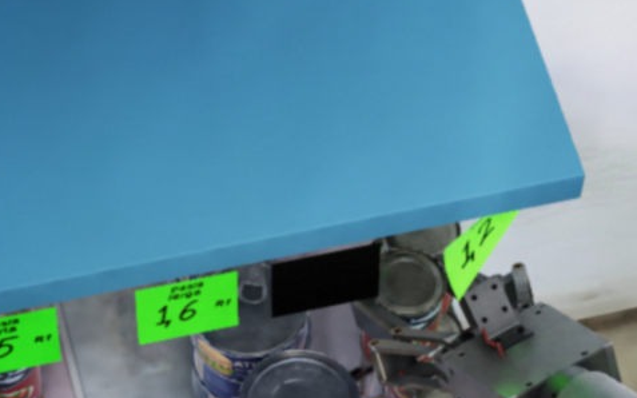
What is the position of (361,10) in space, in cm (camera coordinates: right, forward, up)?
(2.7, 178.7, 12.1)

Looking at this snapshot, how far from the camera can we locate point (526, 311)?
5.965 ft

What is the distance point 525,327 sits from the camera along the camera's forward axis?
179.7 centimetres

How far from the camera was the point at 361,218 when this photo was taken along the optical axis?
5.584ft

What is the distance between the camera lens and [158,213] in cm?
169.8

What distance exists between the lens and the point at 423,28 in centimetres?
178.1

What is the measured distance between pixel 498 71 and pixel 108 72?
247mm

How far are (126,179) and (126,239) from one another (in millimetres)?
44

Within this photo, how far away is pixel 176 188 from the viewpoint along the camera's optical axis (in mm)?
1708

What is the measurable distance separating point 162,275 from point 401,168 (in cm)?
16.3

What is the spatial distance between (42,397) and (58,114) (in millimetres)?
413

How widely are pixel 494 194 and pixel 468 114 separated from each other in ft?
0.198

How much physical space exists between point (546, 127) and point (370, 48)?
12.4cm

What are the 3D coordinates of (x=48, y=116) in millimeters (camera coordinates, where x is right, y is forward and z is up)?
(-169, 1733, 51)

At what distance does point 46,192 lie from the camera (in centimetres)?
170.2

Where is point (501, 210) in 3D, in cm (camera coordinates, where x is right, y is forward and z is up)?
(11.4, 173.4, -0.7)

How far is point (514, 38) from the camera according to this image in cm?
178.0

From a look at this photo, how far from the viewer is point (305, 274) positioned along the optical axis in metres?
1.731
